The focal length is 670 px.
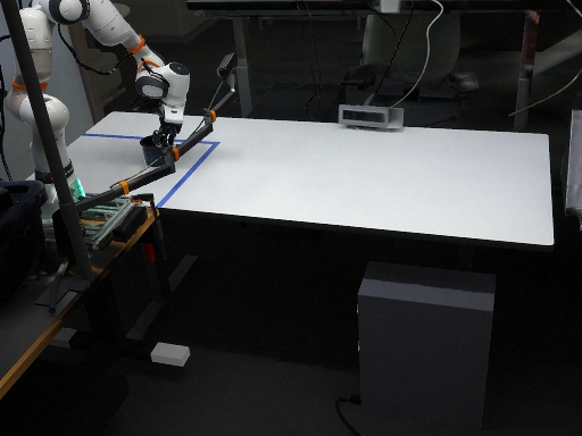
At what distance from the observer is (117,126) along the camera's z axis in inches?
114.50

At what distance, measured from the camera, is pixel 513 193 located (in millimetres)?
2174

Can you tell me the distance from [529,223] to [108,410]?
4.880ft

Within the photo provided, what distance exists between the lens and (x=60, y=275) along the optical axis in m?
1.940

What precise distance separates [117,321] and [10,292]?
2.377ft

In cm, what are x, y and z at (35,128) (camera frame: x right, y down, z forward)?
(-77.8, -27.2, 204.3)

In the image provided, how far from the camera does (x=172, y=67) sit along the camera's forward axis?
2256 mm

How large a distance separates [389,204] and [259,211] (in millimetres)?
423

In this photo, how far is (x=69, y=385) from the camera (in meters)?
2.305

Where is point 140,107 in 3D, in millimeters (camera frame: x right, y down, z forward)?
(-530, -390, 2359)

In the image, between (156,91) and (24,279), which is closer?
(24,279)

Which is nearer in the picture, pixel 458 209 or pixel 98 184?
pixel 458 209

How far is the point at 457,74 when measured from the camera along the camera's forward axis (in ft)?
10.554

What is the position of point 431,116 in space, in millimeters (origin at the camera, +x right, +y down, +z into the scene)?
(696, -505, 3324)

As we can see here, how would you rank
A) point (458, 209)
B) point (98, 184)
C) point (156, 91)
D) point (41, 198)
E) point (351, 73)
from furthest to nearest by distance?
point (351, 73) → point (98, 184) → point (156, 91) → point (458, 209) → point (41, 198)

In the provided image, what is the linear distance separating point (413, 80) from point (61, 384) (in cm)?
219.6

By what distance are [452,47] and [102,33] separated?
1863mm

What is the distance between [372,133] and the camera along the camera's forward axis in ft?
8.687

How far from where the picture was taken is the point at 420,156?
2.450 metres

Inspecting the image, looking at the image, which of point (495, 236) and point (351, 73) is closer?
point (495, 236)

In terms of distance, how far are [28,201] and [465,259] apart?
1485mm

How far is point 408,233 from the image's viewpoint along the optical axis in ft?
6.676

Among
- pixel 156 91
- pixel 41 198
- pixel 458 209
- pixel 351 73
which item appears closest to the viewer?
pixel 41 198
